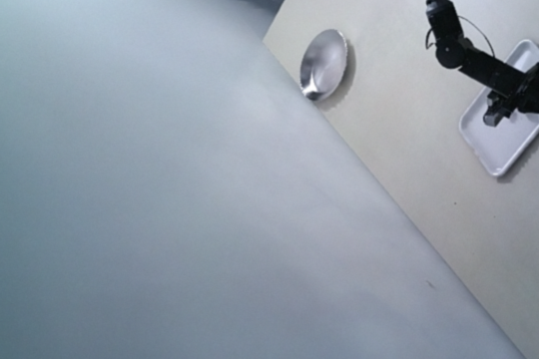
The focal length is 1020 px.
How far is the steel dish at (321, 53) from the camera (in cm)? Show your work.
True size ≈ 19.4 cm
Edges: (311, 100), (335, 30)
Apparent size = √((335 - 311)² + (100 - 30)²) = 74 px
Depth = focal length × true size / apparent size = 1020 × 19.4 / 74 = 267.4 cm
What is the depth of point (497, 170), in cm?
215.6
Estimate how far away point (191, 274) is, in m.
1.611
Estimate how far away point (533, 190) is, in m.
2.079
